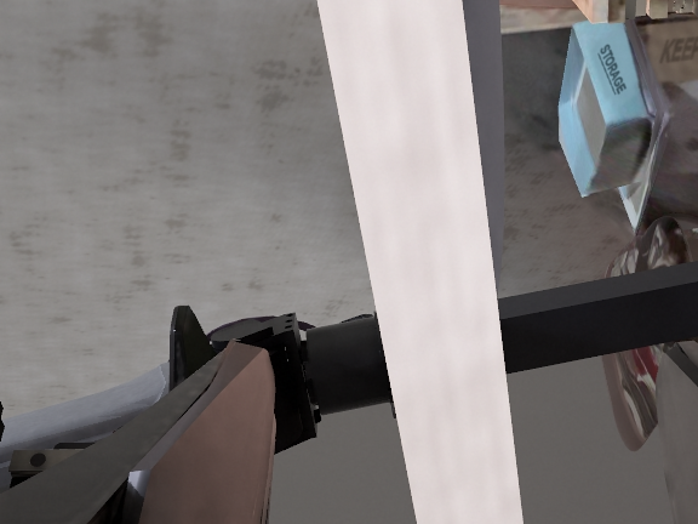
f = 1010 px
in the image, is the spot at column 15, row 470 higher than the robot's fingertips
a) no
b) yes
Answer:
a) no
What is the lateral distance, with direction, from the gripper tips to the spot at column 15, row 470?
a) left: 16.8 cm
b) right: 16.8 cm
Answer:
a) left: 16.8 cm
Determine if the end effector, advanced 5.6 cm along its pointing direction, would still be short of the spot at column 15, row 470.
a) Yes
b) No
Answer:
a) Yes
